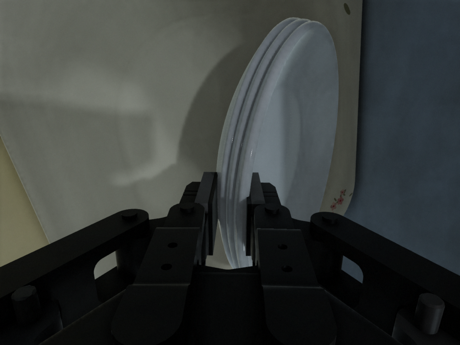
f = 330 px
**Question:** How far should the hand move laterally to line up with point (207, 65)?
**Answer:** left: 0.015 metres

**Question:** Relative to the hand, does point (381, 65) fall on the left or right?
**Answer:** right

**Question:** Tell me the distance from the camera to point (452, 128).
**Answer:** 0.229 metres

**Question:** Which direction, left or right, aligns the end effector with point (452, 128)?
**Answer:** right

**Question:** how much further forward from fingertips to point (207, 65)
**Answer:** 0.072 metres

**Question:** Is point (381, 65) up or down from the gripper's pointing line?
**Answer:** up

